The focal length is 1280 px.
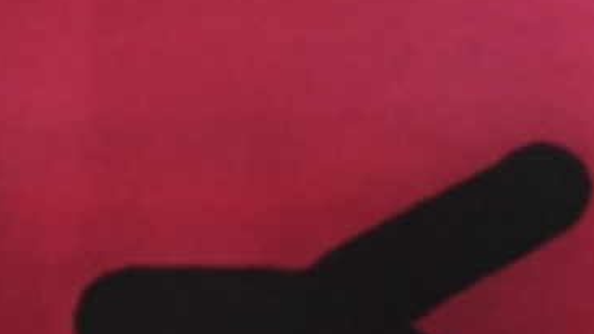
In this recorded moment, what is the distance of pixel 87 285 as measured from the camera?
0.255 ft

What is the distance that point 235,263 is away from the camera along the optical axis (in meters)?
0.078

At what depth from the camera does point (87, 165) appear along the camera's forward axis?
0.076 m

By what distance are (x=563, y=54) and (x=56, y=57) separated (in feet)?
0.098

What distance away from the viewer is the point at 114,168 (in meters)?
0.076

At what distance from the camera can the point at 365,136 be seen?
0.077 meters

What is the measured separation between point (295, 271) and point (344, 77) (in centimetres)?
1.2

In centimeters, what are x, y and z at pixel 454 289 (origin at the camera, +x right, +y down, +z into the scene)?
(1.0, 0.7, 8.0)

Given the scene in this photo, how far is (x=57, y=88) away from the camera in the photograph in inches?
2.94

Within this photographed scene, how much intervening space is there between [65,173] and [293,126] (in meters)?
0.014

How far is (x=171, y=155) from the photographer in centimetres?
7.6

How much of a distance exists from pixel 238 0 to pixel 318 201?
0.043 feet

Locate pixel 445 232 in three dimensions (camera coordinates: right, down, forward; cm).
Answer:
(0.9, 0.4, 7.9)

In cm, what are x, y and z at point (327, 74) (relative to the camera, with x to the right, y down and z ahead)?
(0.2, -0.5, 7.6)

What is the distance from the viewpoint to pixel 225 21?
0.245ft

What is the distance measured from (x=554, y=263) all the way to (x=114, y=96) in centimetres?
2.9

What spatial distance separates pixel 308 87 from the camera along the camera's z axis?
0.249 ft
